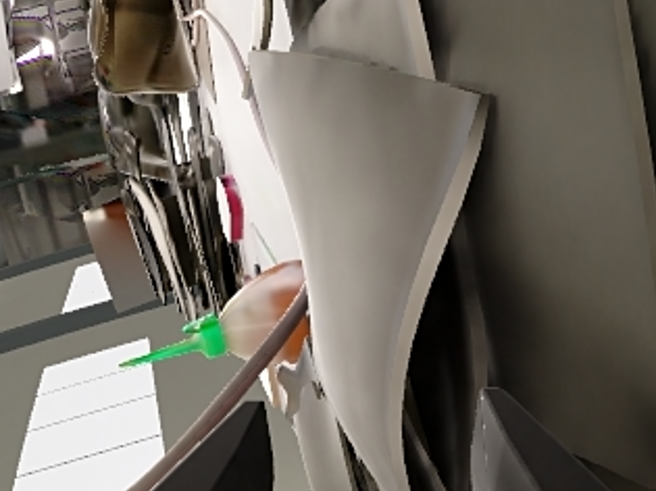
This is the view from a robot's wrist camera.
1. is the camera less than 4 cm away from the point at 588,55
no
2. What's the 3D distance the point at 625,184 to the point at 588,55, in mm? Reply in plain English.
The estimated distance from the point at 588,55 to the point at 625,184 is 20 mm.
